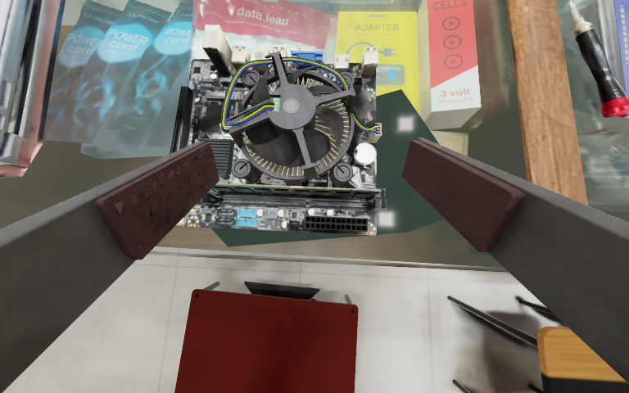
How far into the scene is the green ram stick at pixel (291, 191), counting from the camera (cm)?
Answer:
15.3 centimeters
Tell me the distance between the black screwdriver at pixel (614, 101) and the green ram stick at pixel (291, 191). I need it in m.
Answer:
0.296 meters
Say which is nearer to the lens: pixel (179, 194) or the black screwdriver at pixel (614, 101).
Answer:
pixel (179, 194)
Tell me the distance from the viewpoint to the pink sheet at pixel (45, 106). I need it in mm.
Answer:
192 millimeters
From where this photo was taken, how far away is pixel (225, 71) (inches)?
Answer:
7.1 inches
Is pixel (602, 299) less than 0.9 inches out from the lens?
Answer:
no
